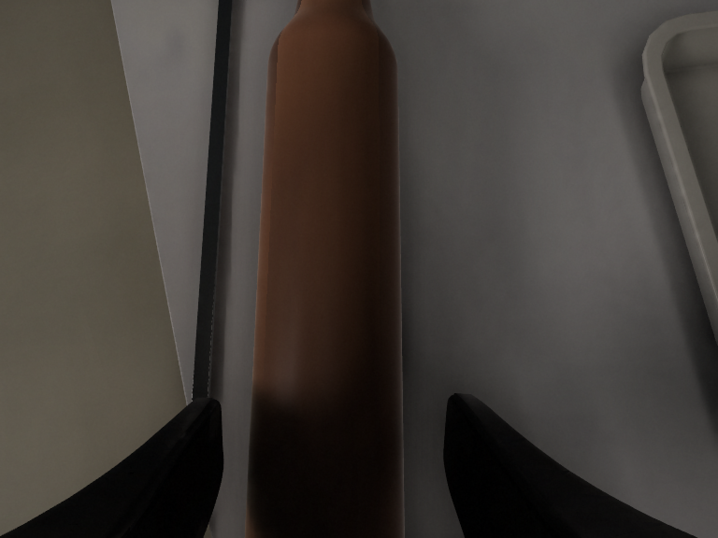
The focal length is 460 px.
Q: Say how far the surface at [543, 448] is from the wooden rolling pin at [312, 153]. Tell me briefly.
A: roughly 11.4 cm
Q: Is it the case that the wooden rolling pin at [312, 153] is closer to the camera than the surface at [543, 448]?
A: yes
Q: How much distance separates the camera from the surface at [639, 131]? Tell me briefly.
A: Around 16.8 cm.
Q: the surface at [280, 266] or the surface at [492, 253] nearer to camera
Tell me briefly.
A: Looks like the surface at [280, 266].
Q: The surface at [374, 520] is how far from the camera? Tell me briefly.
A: About 10.5 cm from the camera.
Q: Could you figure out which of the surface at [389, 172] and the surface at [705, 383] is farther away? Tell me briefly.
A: The surface at [705, 383] is farther.
